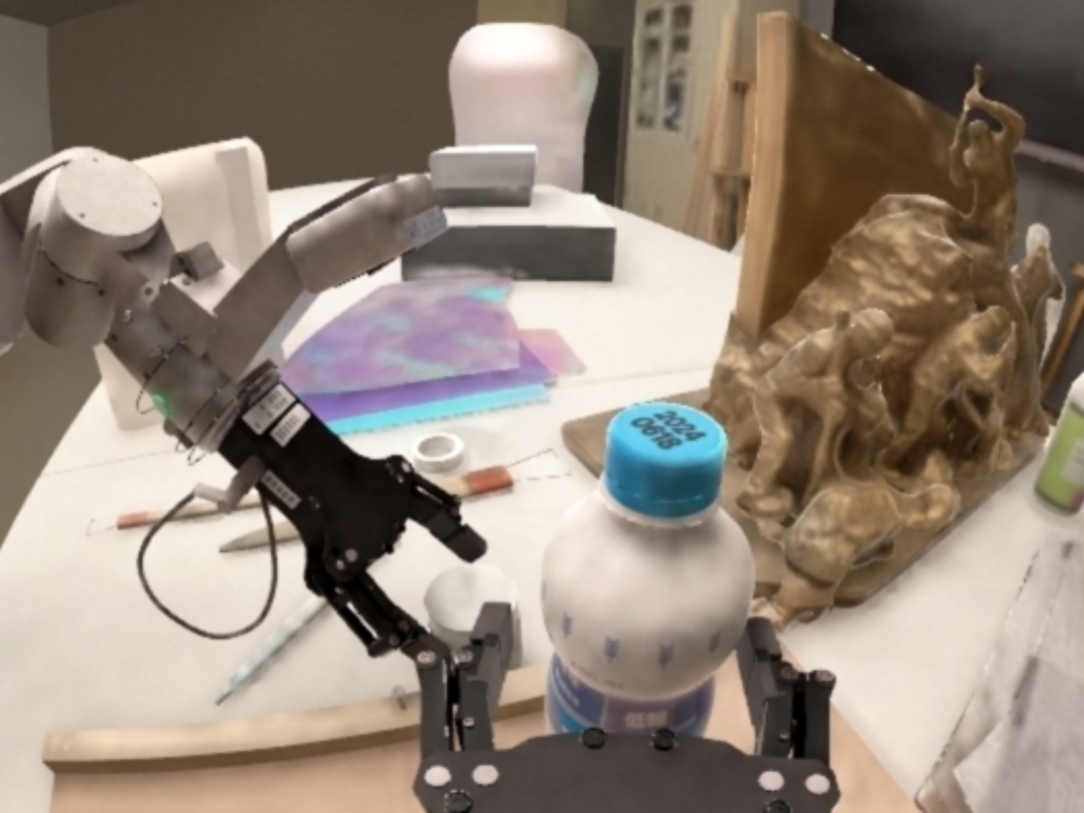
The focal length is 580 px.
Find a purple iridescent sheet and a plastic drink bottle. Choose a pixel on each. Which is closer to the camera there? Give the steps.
Purple iridescent sheet: at (416, 321), depth ~ 74.8 cm
Plastic drink bottle: at (617, 578), depth ~ 14.1 cm
Comparison: 14.1 < 74.8
Answer: plastic drink bottle
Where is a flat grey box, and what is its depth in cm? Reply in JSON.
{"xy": [557, 238], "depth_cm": 92.4}
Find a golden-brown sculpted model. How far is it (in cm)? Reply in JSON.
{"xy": [936, 371], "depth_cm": 41.0}
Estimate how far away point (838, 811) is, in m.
0.233
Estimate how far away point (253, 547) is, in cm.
37.0
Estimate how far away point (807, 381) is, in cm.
36.5
